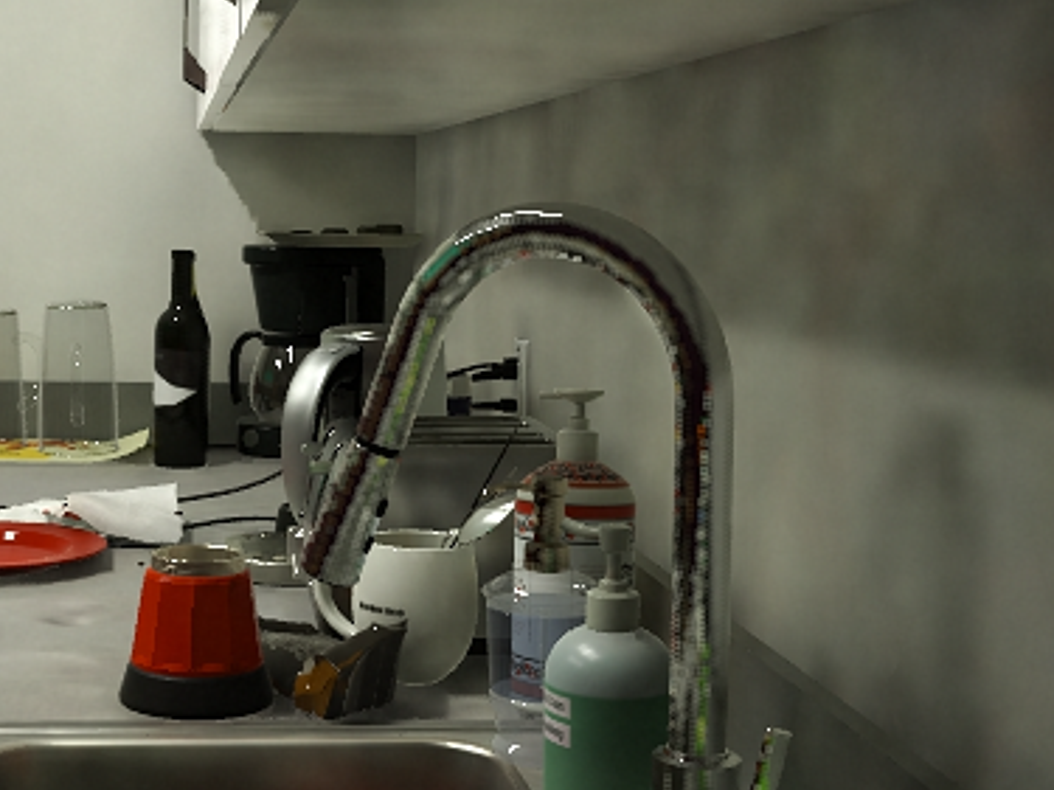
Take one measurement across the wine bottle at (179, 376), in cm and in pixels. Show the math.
Physical size ≈ 30.8 cm
Edges: (179, 250), (179, 469)
Apparent size = 469 − 250 = 219 px
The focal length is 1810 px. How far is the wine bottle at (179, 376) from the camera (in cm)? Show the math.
Depth = focal length × physical size / apparent size = 1810 × 30.8 / 219 = 254.6 cm
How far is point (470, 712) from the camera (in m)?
1.346
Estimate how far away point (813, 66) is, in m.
1.096
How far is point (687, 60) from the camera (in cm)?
134.3
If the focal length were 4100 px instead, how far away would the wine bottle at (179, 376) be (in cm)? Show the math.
Depth = focal length × physical size / apparent size = 4100 × 30.8 / 219 = 576.6 cm
